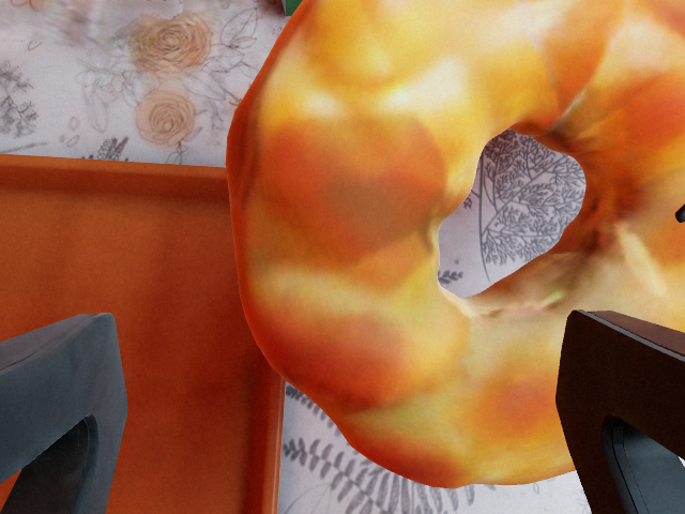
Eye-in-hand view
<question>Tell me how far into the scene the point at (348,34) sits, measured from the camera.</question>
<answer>approx. 10.0 cm</answer>
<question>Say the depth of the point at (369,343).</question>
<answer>approx. 11.1 cm</answer>
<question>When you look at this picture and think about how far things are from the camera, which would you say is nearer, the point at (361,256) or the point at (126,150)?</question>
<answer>the point at (361,256)</answer>
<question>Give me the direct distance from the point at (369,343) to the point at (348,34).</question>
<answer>approx. 4.8 cm</answer>
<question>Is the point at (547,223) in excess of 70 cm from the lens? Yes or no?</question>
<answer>no</answer>
